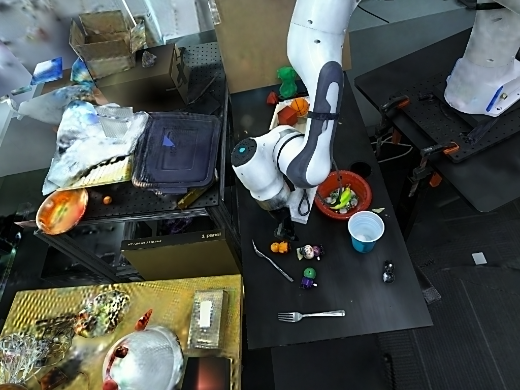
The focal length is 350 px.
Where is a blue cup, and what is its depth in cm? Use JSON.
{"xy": [366, 225], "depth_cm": 103.5}
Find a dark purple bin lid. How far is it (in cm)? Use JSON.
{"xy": [150, 168], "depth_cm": 114.6}
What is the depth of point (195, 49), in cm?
153.6
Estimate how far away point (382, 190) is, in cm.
114.6
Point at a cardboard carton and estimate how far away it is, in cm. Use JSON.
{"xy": [164, 82], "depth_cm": 126.5}
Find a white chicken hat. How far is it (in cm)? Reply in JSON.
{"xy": [157, 367], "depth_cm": 80.3}
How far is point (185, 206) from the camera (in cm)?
113.4
